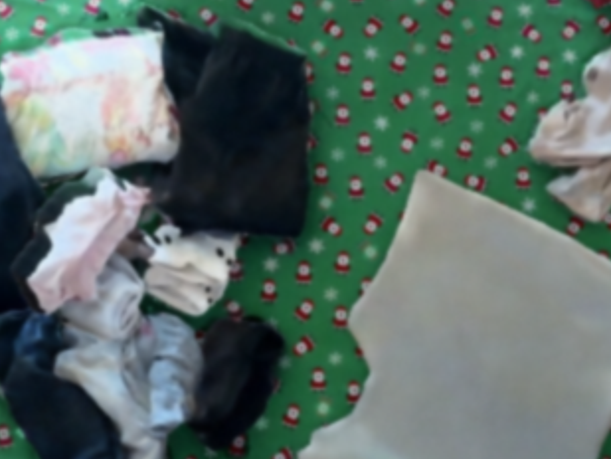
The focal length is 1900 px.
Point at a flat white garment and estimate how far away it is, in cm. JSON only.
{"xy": [546, 363], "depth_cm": 182.7}
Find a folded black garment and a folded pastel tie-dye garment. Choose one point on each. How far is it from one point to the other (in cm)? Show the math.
Folded black garment: pixel (238, 119), depth ≈ 179.1 cm
Folded pastel tie-dye garment: pixel (46, 91), depth ≈ 178.5 cm
Gap in the image plane ≈ 18.2 cm
Depth gap = 179.1 - 178.5 = 0.6 cm
Distance = √(gap in the image plane² + depth gap²) = √(18.2² + 0.6²) = 18.2 cm
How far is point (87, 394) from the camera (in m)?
1.74
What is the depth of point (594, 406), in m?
1.82
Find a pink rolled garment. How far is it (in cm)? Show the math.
Position in the image: (93, 204)
Opposite edges: (15, 280), (146, 198)
Size in the image = √((146 - 15)² + (280 - 198)²) = 155 px
Actual size ≈ 14.3 cm
Depth = focal length · actual size / size in the image = 1900 · 14.3 / 155 = 175.3 cm
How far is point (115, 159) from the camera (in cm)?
178.2
